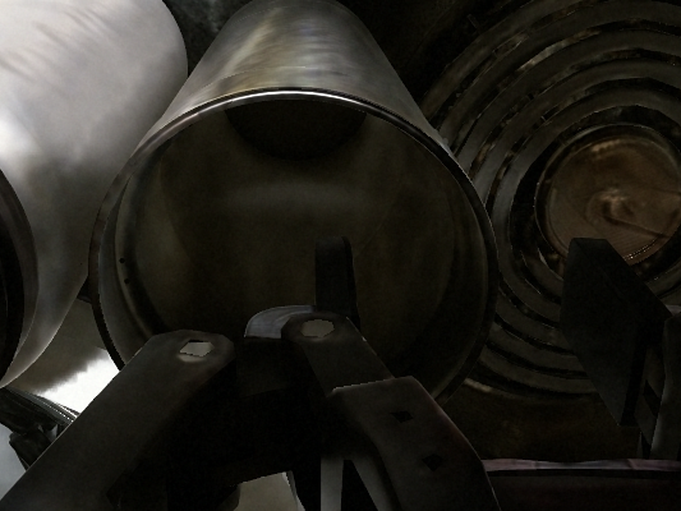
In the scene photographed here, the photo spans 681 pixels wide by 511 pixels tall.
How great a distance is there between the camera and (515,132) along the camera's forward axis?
1.069ft

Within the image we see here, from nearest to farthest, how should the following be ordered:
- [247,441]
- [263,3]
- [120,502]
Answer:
[120,502]
[247,441]
[263,3]

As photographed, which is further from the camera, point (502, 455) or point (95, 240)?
point (502, 455)

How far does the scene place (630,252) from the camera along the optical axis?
354 mm

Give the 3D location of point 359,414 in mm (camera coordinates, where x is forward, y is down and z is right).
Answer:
(94, 19, 2)

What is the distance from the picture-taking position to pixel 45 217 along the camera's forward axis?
0.141 metres

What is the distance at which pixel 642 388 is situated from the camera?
13.4 cm

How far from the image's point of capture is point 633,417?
138 millimetres

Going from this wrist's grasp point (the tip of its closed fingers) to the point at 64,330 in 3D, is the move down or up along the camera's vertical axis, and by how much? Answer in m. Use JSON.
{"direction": "down", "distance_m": 0.023}

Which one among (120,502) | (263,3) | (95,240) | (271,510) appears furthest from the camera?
(263,3)

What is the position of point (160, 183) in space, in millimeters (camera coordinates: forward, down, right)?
(194, -18, -44)

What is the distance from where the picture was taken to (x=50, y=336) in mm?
154

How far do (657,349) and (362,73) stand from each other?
0.265 ft

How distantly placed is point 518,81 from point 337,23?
10.9cm

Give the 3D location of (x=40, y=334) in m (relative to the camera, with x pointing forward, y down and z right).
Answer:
(0.150, 0.015, -0.057)

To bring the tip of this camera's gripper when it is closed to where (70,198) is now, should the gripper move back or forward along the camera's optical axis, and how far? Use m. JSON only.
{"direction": "back", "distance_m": 0.021}

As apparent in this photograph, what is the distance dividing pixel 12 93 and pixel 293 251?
11.9cm

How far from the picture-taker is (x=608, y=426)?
1.335 feet

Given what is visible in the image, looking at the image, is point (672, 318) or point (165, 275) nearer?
point (672, 318)

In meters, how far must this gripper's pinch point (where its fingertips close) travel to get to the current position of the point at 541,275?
0.195

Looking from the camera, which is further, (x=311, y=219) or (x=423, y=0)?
(x=423, y=0)

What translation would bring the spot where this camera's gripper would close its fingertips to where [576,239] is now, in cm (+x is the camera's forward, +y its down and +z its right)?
(-0.9, -0.8, 2.3)

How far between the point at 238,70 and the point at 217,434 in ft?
0.257

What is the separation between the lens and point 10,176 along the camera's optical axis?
136 mm

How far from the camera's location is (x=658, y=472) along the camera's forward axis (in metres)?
0.095

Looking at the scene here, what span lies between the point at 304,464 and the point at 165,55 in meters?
0.189

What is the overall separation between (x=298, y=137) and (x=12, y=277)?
205mm
